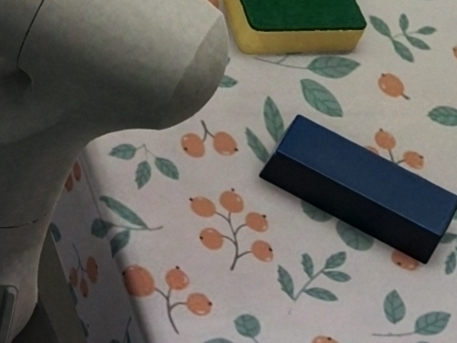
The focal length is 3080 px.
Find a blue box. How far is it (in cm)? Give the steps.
Location: (299, 155)
Opposite edges: (278, 141), (446, 230)
Span in pixels = √((446 − 278)² + (230 − 141)²) = 190 px
True span ≈ 15.7 cm
Distance = focal length × true span / span in pixels = 3080 × 15.7 / 190 = 254.5 cm
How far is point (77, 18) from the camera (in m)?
2.101
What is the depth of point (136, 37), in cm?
209.8
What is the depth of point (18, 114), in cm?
217.5
